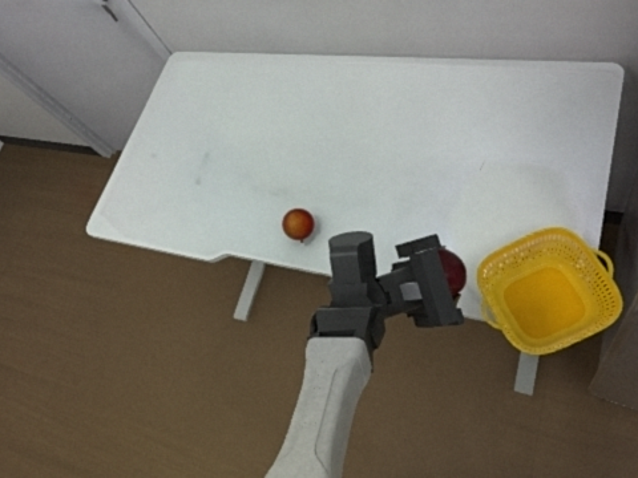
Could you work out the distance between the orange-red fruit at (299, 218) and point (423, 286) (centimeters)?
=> Around 52.6 cm.
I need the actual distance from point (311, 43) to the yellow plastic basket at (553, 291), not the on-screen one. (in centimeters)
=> Around 85.7 cm.
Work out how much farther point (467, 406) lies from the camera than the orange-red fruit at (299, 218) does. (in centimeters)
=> Around 52.7 cm.
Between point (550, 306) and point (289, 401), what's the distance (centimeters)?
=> Around 112.4 cm.
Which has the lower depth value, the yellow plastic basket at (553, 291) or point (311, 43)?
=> The yellow plastic basket at (553, 291).
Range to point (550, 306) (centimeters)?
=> Around 94.7 cm.
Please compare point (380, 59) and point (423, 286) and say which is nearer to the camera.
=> Point (423, 286).
